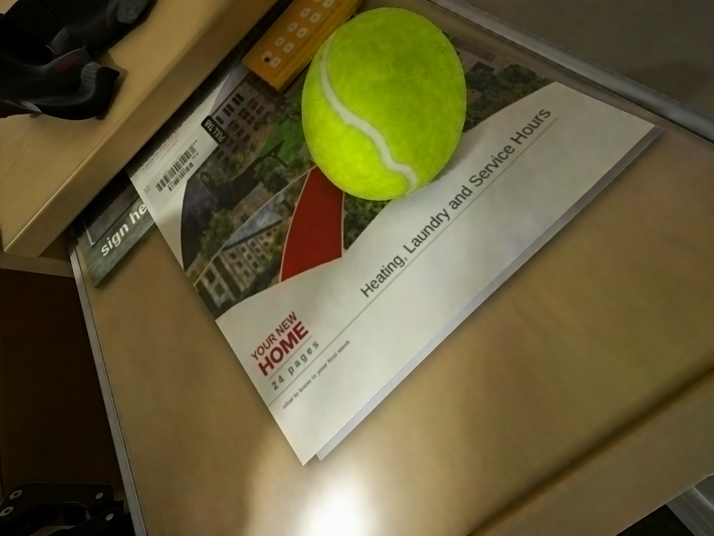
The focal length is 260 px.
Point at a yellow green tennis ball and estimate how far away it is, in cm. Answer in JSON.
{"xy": [388, 102], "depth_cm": 7.9}
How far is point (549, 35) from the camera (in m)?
0.225
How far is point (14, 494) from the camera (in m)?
0.171
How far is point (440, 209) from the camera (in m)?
0.128
